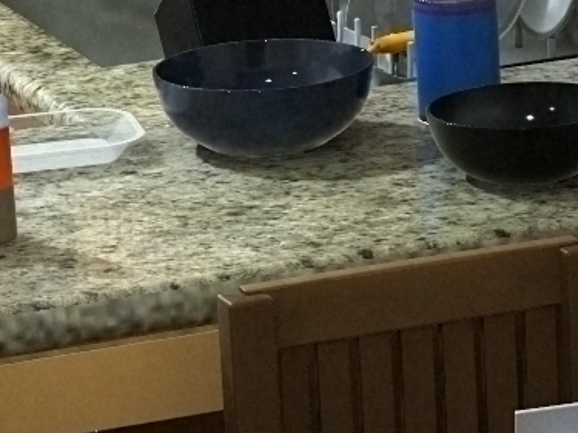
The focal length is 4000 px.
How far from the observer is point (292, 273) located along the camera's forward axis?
3018 millimetres

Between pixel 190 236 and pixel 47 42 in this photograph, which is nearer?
pixel 190 236

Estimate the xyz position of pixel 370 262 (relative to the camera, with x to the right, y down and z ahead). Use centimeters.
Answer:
(6.2, 3.5, 303.8)

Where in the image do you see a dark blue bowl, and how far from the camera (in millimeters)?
(235, 93), 3279 millimeters

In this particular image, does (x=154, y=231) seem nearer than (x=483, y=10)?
Yes

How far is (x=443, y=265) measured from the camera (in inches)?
118.02

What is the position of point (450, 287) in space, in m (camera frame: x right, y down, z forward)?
(0.122, 0.053, 3.004)

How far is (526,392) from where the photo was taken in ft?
10.017

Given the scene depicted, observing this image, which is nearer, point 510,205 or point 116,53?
point 510,205

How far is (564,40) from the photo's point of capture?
4.103m

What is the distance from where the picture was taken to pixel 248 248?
306.8 cm

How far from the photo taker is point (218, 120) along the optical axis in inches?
129.78

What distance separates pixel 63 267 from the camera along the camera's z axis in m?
3.047

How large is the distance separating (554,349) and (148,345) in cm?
31.3

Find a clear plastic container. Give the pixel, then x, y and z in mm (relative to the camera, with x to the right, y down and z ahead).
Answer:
(82, 142), at (-176, -63, 3415)

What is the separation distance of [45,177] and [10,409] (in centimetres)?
39.2

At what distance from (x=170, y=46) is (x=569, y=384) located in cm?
76.5

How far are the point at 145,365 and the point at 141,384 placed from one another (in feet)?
0.048

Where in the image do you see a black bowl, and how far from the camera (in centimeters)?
(489, 134), 316.1 centimeters

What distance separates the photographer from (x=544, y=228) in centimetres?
308.8
